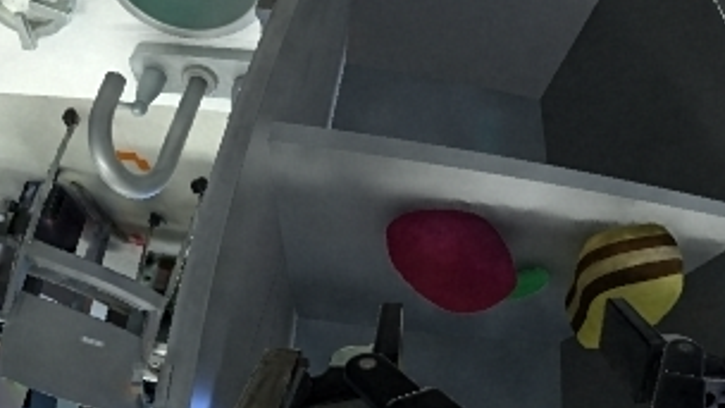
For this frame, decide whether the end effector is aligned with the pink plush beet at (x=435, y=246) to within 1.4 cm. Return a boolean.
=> False
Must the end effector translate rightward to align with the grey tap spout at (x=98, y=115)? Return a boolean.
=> False
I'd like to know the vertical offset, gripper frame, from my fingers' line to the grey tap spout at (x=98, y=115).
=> Up by 7.8 cm
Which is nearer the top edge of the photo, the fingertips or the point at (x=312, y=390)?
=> The fingertips
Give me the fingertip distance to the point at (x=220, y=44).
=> 36.8 cm
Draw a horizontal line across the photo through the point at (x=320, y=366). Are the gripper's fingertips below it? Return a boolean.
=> False
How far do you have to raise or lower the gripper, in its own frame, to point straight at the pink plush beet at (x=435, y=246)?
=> Up by 2.2 cm
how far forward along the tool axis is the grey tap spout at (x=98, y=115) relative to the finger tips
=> 13.9 cm
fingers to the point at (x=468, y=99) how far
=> 40.3 cm
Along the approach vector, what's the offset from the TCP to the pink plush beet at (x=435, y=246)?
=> 1.4 cm
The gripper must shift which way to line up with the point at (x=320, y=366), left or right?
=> Left
